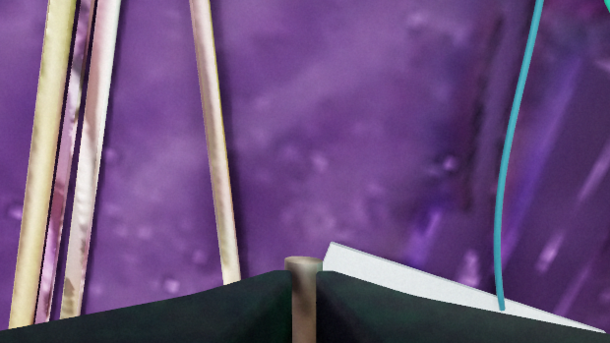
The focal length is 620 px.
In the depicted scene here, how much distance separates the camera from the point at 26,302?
0.449ft

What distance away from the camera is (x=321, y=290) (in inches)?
2.44

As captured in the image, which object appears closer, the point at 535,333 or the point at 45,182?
the point at 535,333

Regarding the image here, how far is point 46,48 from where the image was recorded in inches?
4.79

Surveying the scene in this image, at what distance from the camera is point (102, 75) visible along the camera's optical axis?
123 mm

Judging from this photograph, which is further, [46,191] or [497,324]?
[46,191]

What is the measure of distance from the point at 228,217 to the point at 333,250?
0.077 ft

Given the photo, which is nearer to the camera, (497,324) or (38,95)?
(497,324)

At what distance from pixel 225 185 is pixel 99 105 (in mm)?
30

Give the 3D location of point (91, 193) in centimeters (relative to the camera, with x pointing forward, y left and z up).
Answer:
(13.0, 4.5, -0.5)

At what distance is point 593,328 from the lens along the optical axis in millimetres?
140

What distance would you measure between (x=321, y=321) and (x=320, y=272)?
1.5 centimetres

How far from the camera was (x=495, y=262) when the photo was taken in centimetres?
13.3

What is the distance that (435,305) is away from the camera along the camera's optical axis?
44 millimetres

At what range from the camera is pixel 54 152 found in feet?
0.42

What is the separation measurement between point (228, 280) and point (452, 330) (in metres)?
0.10

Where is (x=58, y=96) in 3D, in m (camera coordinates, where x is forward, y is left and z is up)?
(0.125, 0.049, 0.015)
